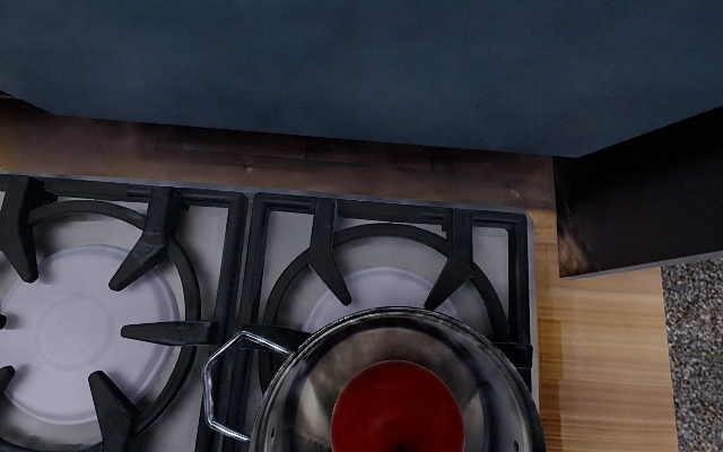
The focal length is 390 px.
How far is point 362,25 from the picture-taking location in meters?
0.083

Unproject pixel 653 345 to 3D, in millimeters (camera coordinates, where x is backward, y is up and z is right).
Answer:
(-204, -62, 152)

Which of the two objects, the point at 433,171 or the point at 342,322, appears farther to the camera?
the point at 433,171

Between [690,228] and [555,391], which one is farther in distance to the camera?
[555,391]

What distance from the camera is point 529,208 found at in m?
0.217

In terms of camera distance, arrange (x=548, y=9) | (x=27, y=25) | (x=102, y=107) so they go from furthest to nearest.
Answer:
(x=102, y=107)
(x=27, y=25)
(x=548, y=9)

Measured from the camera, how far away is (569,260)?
20.1 centimetres

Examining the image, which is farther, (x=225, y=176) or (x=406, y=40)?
(x=225, y=176)

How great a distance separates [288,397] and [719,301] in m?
0.928

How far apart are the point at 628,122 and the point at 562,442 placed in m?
0.155

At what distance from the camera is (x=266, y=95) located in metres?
0.126

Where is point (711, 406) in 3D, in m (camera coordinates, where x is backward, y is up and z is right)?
(-0.708, -0.325, 0.631)

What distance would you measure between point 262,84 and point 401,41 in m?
0.048

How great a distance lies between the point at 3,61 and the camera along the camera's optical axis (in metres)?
0.116

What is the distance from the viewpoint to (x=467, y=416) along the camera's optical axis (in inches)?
6.32

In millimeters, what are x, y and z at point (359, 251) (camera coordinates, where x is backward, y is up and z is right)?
(-196, -13, -1)

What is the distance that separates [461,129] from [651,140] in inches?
2.94

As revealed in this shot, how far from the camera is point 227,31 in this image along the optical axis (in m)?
0.089

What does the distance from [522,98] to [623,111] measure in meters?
0.032

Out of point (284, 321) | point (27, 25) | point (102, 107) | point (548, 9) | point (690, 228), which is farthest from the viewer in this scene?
point (284, 321)

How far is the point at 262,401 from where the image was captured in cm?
13.1

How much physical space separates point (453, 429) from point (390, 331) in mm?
47

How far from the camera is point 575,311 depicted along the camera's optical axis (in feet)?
0.678
